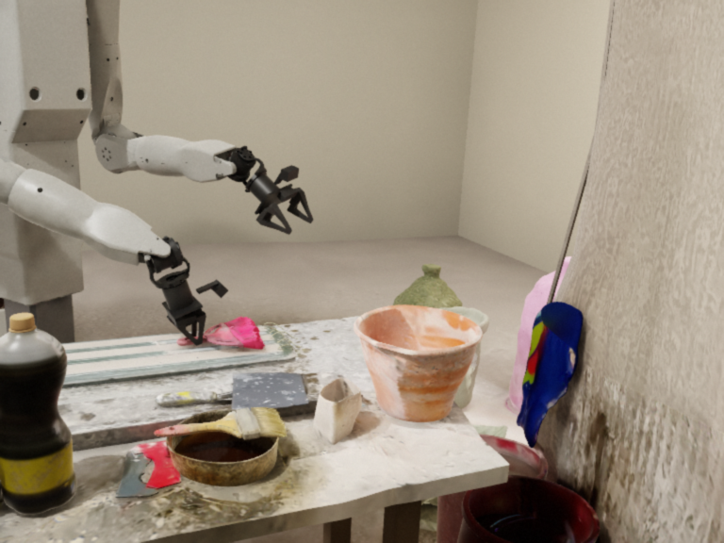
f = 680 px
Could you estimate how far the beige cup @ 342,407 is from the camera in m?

Somewhere near 1.19 metres.

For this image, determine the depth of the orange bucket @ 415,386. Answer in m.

I'd estimate 1.23 metres.

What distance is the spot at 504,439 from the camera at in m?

1.97 metres or so.

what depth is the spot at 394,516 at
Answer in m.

Around 1.20 metres.

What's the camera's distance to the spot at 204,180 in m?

That's 1.70 metres.

